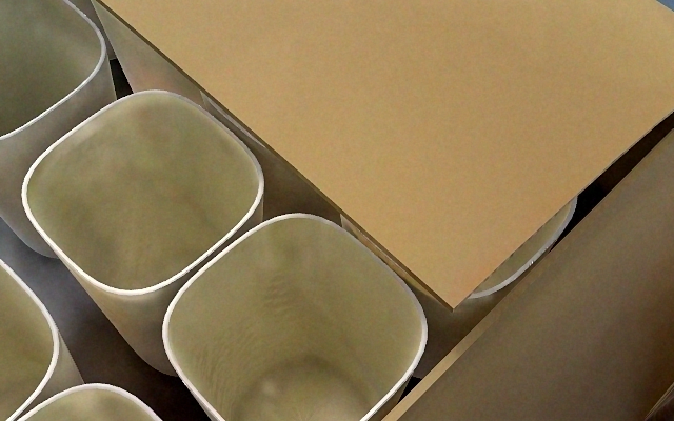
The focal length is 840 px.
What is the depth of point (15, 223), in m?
0.531
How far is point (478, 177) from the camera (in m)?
0.388
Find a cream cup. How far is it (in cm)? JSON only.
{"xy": [286, 280], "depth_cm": 46.1}
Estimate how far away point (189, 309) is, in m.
0.406
